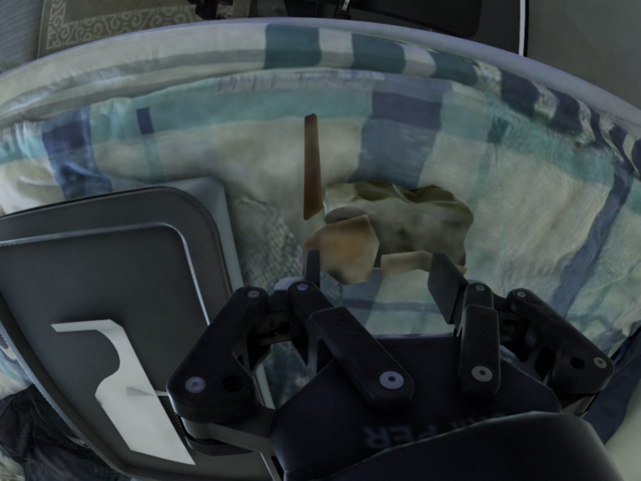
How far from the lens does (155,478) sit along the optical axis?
0.301 metres

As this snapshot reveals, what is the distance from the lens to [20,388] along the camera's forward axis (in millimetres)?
396

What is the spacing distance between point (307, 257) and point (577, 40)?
1383 millimetres

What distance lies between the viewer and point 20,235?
0.487 feet

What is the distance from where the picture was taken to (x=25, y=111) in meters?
0.203

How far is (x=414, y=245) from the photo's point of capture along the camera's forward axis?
22.2 centimetres

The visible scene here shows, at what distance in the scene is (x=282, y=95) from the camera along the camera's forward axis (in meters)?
0.224

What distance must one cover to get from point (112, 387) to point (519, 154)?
0.430m

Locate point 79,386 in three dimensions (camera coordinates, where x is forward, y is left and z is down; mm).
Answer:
(229, 234, 141)

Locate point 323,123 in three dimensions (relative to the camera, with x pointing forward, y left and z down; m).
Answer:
(0.235, -0.003, -0.089)

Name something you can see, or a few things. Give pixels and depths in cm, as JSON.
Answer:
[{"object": "white card", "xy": [156, 439], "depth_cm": 25.0}]

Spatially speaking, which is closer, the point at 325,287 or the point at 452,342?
the point at 452,342

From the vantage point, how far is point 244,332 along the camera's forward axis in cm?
9.8

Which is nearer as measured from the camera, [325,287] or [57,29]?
[325,287]

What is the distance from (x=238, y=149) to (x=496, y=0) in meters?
1.537

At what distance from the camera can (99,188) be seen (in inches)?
10.39

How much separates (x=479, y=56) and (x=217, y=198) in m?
0.263

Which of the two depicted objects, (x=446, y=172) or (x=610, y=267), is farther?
(x=610, y=267)
